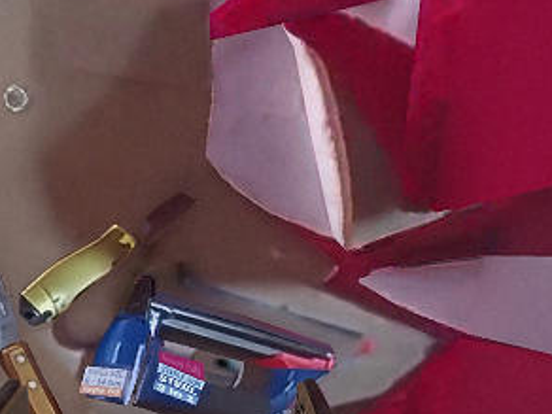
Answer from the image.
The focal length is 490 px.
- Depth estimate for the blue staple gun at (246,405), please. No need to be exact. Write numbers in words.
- Forty-nine centimetres.
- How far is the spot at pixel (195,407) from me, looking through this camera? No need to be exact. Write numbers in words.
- Forty-eight centimetres.
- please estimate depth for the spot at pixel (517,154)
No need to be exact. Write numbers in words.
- Forty-four centimetres.
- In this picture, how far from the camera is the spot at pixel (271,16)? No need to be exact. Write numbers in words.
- Forty-one centimetres.
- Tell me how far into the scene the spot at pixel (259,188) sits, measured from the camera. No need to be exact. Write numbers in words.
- Forty-eight centimetres.
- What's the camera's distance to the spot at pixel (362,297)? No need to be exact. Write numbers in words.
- Fifty-one centimetres.
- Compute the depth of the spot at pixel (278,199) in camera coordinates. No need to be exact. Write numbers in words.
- Forty-nine centimetres.
